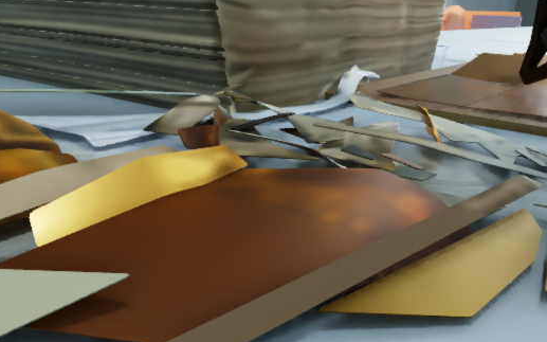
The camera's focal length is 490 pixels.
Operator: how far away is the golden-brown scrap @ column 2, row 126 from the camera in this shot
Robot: 0.251 m
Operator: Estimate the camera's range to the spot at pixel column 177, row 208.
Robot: 0.163 m
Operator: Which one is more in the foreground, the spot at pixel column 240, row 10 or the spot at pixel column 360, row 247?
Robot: The spot at pixel column 360, row 247
